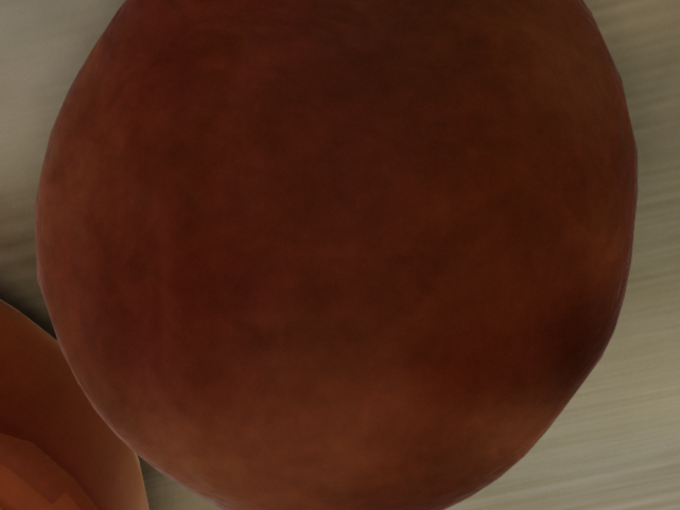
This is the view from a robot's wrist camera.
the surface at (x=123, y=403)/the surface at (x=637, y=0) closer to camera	The surface at (x=123, y=403).
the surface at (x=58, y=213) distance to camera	10 centimetres.
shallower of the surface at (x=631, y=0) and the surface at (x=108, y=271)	The surface at (x=108, y=271).
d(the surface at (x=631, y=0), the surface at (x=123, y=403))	10 centimetres.
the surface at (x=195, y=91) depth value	8 centimetres.
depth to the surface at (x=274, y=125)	8 centimetres.
